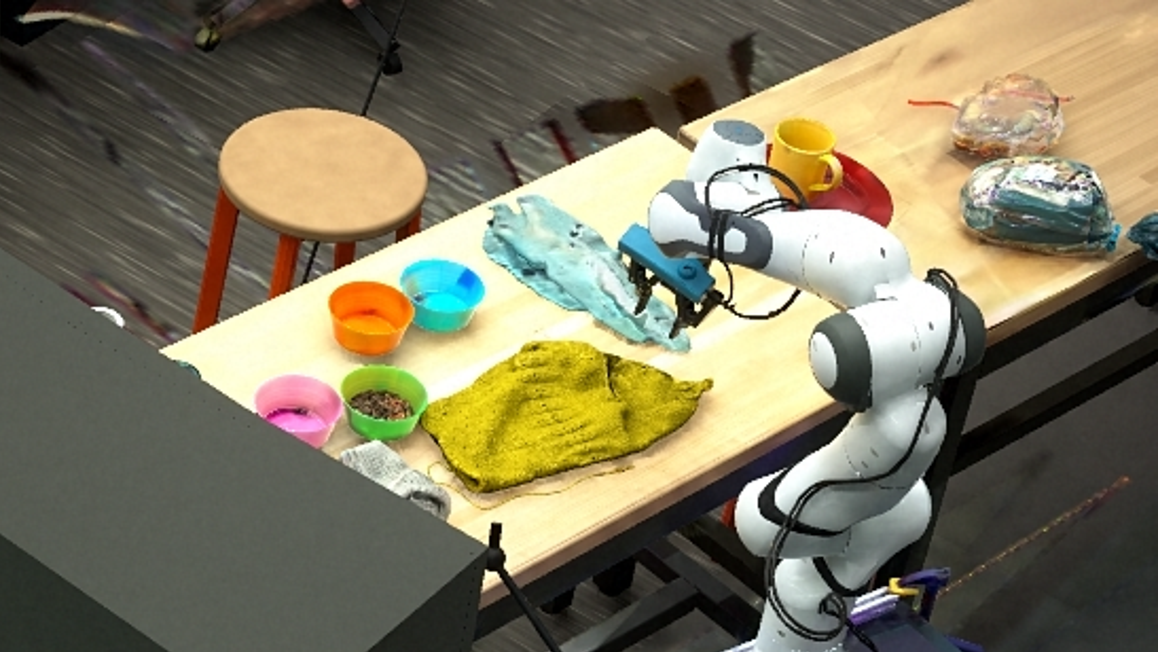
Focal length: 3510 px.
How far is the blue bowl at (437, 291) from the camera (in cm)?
499.5
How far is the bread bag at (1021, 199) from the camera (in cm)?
512.8
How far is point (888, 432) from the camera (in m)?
4.170
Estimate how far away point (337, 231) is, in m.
5.486
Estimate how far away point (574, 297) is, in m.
4.918
